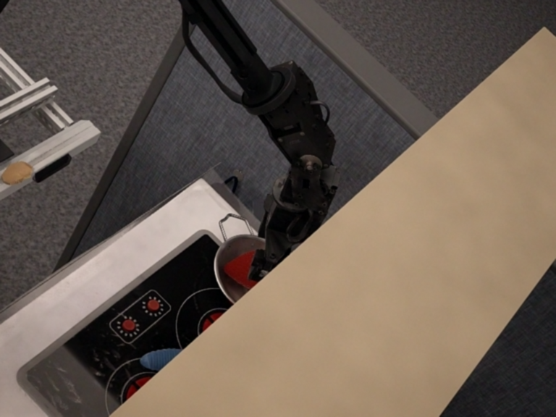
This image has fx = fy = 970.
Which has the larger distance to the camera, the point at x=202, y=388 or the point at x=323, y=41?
the point at x=323, y=41
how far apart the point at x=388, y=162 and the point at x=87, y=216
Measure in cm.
54.1 centimetres
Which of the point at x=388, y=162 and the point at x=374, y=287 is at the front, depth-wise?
the point at x=374, y=287
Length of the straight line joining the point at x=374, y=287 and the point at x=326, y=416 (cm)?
8.7 centimetres
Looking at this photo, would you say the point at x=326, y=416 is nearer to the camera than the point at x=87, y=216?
yes
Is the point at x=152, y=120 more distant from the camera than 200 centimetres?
no
